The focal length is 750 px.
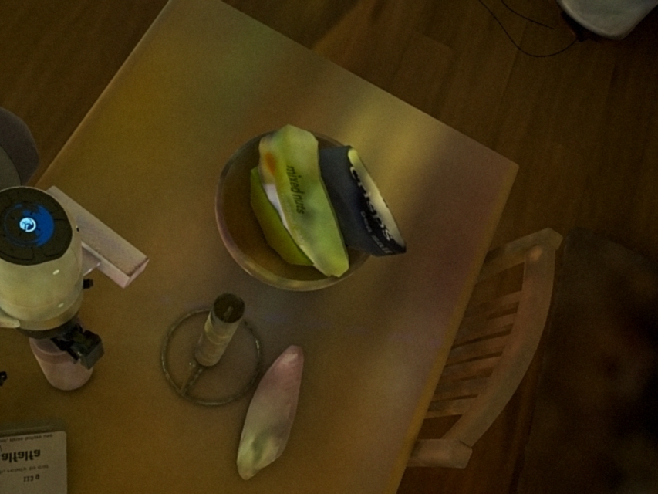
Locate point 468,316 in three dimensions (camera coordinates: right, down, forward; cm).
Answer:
(28.2, 14.1, 150.4)

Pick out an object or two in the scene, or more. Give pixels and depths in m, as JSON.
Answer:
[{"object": "dining chair", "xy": [541, 249], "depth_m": 1.344}, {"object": "green snack bag", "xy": [306, 228], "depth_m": 1.144}, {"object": "cylinder", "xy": [233, 308], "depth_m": 1.026}]

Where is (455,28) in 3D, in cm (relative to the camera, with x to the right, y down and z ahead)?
(43.3, -74.5, 254.9)

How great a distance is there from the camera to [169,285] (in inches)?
49.13

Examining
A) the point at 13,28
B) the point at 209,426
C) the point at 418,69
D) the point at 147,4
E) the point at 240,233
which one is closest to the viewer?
the point at 209,426

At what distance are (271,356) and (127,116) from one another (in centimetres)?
49.6

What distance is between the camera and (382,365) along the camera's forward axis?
129.2 cm

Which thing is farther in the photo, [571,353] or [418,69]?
[418,69]

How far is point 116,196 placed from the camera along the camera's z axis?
1.278 meters

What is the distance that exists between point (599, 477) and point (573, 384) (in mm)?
266

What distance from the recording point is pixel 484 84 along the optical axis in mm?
2498

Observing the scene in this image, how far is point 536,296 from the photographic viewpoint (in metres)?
1.299

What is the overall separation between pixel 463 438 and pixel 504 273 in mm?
1159

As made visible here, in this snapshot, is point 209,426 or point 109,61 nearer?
point 209,426

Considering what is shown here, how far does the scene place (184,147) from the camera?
134.0 cm

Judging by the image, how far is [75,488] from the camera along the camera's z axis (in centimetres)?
111.0

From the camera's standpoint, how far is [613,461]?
6.962 ft

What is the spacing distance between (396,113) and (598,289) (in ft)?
3.796
